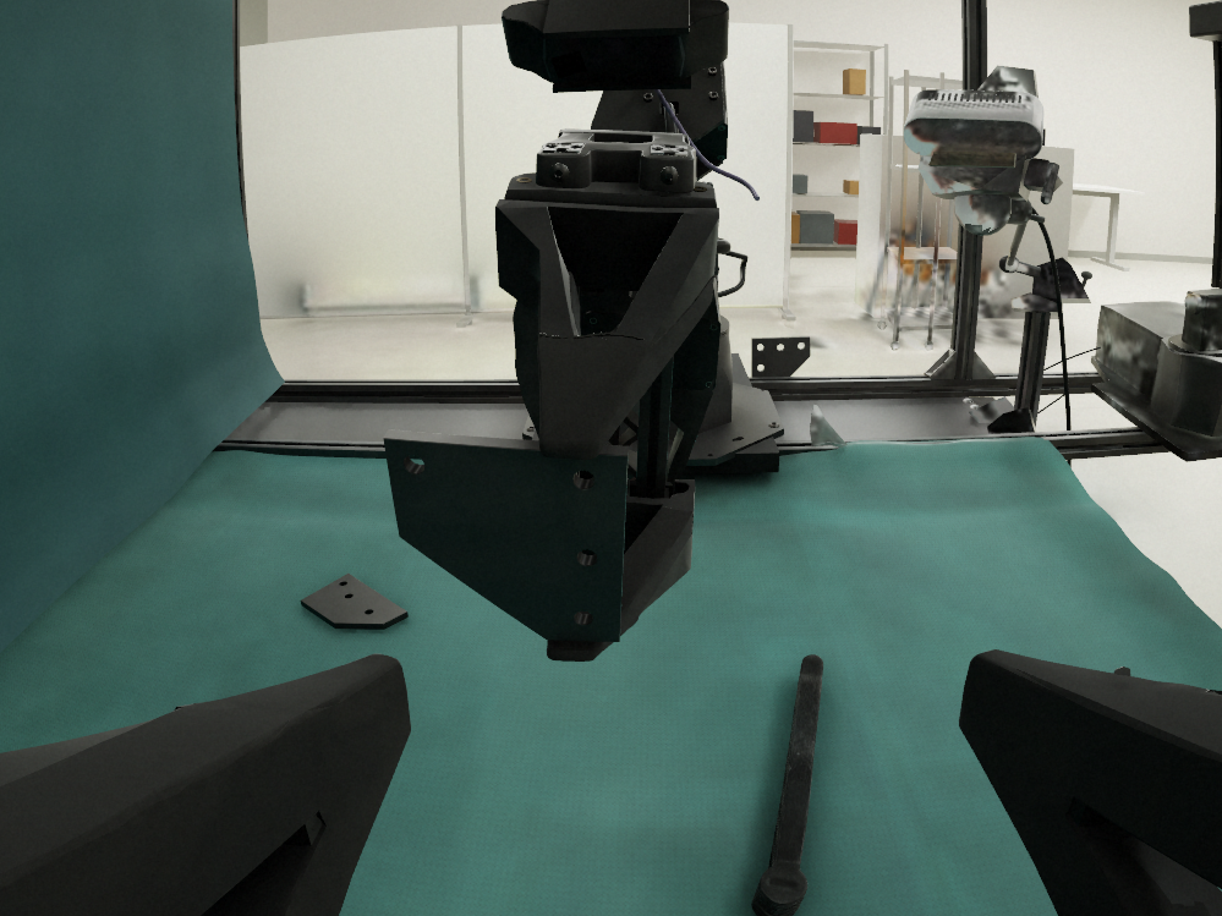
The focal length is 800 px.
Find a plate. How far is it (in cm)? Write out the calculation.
Position in the image: (459, 506)
Edge pixels: (398, 529), (623, 545)
Apparent size = sqrt((623 - 398)^2 + (545 - 529)^2) = 226 px
True size ≈ 5.3 cm
Depth = focal length * true size / apparent size = 800 * 5.3 / 226 = 18.8 cm
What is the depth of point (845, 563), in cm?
47.4
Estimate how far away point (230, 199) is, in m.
0.694
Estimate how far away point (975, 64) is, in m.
0.694
